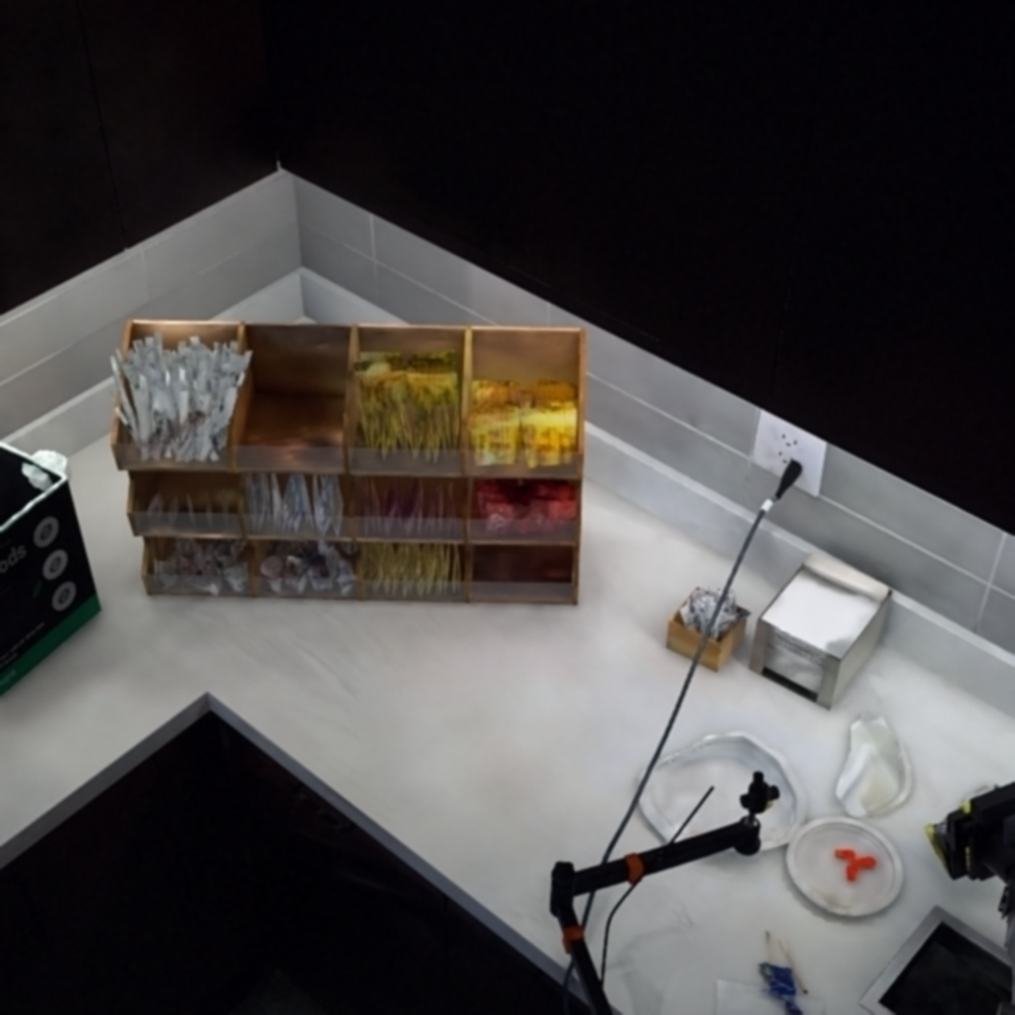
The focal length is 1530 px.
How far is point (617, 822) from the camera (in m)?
2.084
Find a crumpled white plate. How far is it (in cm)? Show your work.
Position in the image: (867, 789)
Opposite edges: (847, 760), (911, 776)
Size in the image = sqrt((911 - 847)^2 + (776 - 760)^2) = 66 px
Real size: about 9.0 cm
Distance from the camera = focal length * real size / size in the image = 1530 * 9.0 / 66 = 208.6 cm
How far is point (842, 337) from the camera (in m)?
1.638
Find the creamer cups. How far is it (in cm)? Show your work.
Position in the image: (329, 563)
Opposite edges: (267, 558), (343, 560)
Size in the image = sqrt((343 - 267)^2 + (560 - 558)^2) = 76 px
Real size: about 11.9 cm
Distance from the camera = focal length * real size / size in the image = 1530 * 11.9 / 76 = 239.6 cm
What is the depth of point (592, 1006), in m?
1.573
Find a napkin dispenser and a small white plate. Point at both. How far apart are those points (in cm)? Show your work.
Napkin dispenser: at (817, 644), depth: about 217.7 cm
Small white plate: at (871, 887), depth: about 200.8 cm
Gap across the image: about 30.6 cm
Depth gap = 217.7 - 200.8 = 16.9 cm
Total distance = sqrt(gap across the image^2 + depth gap^2) = sqrt(30.6^2 + 16.9^2) = 35.0 cm
